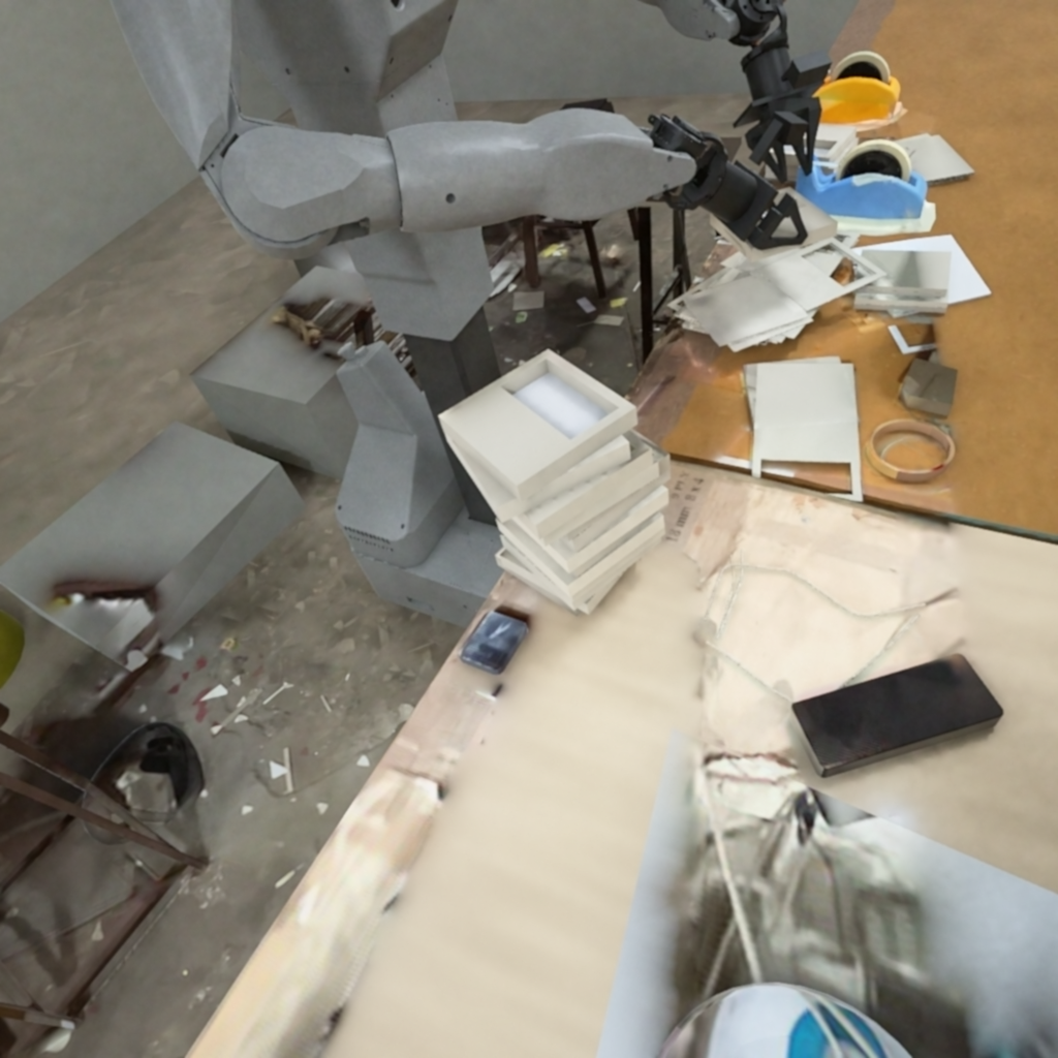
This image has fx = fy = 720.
What's the range from the camera to the flat board located at x=826, y=424?
A. 34.5 inches
B. 19.1 inches
=> A
depth from camera for the shallow box located at x=526, y=432
A. 12.5 inches
B. 23.1 inches
C. 42.5 inches
=> B
To pick up the shallow box located at x=526, y=432, how wide is it across?
A. 1.8 inches
B. 3.0 inches
C. 4.9 inches
=> C
Can I get the width of the black rectangular slab located at x=873, y=721?
A. 3.8 inches
B. 2.6 inches
C. 1.2 inches
D. 1.8 inches
=> B
Which lies at the greater depth: the black rectangular slab located at x=873, y=721 or the tape roll located at x=896, y=471?
A. the tape roll
B. the black rectangular slab
=> A
